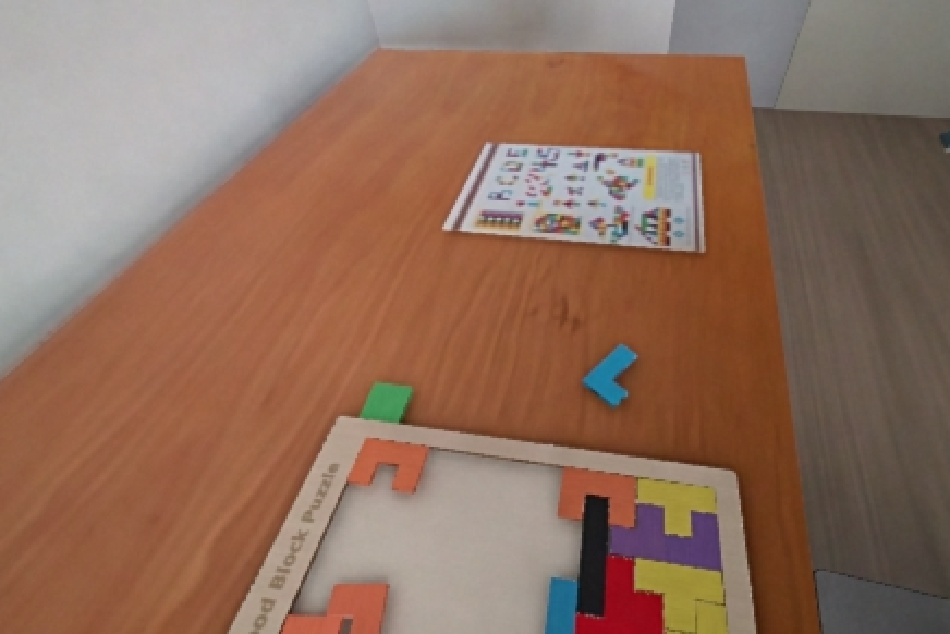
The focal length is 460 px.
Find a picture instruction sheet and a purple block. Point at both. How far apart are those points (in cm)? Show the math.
Picture instruction sheet: at (617, 184), depth ≈ 49.3 cm
Purple block: at (702, 530), depth ≈ 26.0 cm
Gap across the image ≈ 25.7 cm
Depth gap = 49.3 - 26.0 = 23.3 cm
Distance = sqrt(gap across the image^2 + depth gap^2) = sqrt(25.7^2 + 23.3^2) = 34.7 cm
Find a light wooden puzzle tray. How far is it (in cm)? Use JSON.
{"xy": [436, 556], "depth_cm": 26.3}
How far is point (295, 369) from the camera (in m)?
0.362
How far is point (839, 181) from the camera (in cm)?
166.6
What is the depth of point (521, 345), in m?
0.364
